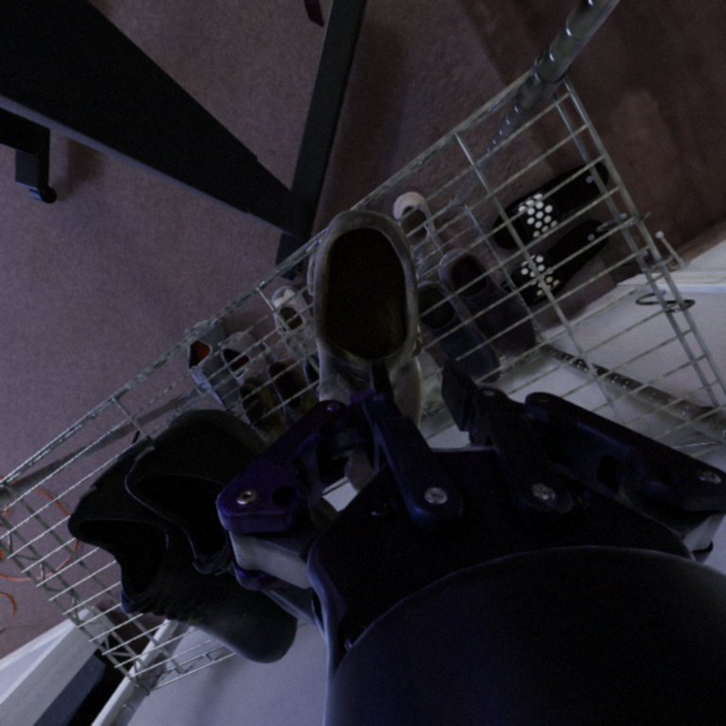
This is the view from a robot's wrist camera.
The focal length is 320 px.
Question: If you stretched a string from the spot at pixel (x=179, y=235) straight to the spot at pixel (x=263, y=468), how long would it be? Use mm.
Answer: 1054 mm

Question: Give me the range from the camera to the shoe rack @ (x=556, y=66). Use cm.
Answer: 24.5 cm

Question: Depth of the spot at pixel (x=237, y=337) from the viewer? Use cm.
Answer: 35.1 cm

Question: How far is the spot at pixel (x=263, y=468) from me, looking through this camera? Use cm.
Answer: 9.0 cm

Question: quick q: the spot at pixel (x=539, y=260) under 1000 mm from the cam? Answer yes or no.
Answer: Yes

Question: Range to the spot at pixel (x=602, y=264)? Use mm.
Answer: 813 mm

